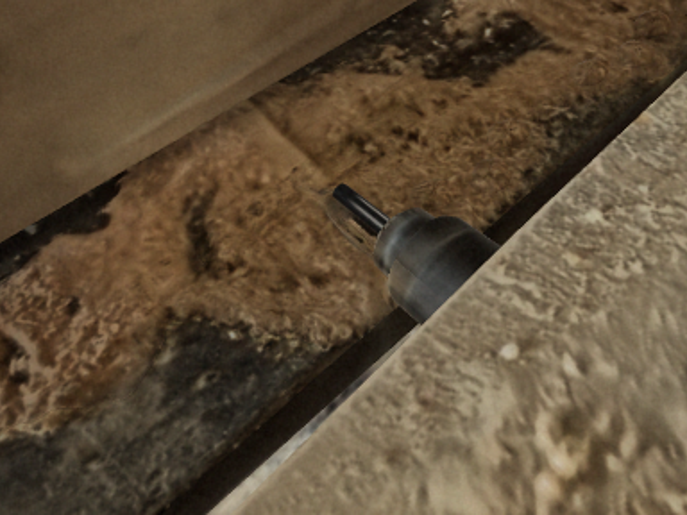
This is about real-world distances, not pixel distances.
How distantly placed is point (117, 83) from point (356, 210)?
0.141 meters

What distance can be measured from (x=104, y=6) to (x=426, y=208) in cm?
19.0

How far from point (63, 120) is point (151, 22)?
0.222 feet

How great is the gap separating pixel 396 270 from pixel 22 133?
0.199 meters

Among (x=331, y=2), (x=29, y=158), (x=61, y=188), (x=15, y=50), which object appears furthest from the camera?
(x=331, y=2)

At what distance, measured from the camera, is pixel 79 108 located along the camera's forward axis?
327mm

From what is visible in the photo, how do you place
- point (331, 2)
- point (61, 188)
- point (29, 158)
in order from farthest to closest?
point (331, 2) → point (61, 188) → point (29, 158)

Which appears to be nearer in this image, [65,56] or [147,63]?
[65,56]

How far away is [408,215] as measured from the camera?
0.977 ft

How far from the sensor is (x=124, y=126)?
35.0cm

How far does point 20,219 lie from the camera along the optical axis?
34.9 centimetres

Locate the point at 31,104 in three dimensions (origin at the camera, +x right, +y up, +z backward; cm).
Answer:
(-15.1, 7.4, -31.0)

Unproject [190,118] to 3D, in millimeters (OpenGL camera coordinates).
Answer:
(-91, 83, -374)

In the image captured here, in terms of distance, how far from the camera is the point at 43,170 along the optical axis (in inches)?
13.32

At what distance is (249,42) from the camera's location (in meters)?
0.362

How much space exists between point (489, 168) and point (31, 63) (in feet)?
0.787

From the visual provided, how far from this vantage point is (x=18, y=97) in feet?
0.998

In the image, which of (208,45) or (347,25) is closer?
(208,45)

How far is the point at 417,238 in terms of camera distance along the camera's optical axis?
280mm

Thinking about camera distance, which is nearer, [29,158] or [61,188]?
[29,158]

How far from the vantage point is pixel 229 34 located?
0.351m

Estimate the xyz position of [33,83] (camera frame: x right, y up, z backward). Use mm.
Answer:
(-147, 83, -304)

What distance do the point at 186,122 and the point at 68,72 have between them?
0.249 feet
